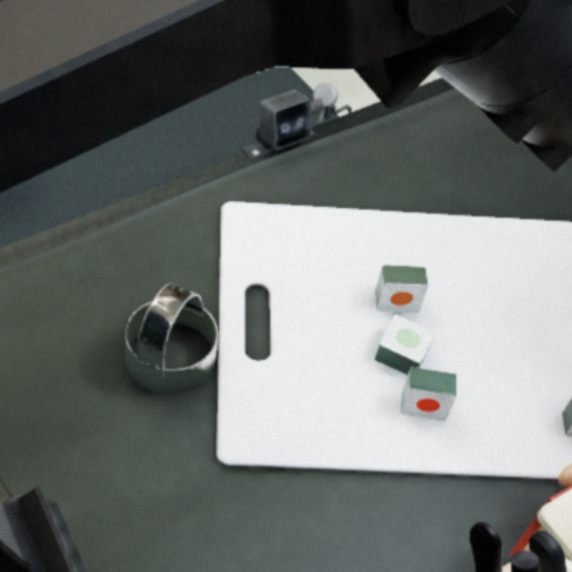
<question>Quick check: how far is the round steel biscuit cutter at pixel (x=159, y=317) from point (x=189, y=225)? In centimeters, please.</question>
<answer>17.8 cm</answer>
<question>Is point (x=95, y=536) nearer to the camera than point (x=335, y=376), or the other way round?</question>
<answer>Point (x=95, y=536)</answer>
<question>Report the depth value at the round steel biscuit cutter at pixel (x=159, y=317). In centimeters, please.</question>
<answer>73.7 cm</answer>
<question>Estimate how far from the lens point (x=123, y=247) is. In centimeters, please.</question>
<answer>87.0 cm</answer>
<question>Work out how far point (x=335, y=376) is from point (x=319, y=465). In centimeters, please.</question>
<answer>8.4 cm</answer>
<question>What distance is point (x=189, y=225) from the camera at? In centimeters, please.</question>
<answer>89.6 cm</answer>
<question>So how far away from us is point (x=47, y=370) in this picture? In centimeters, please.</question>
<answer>77.8 cm</answer>
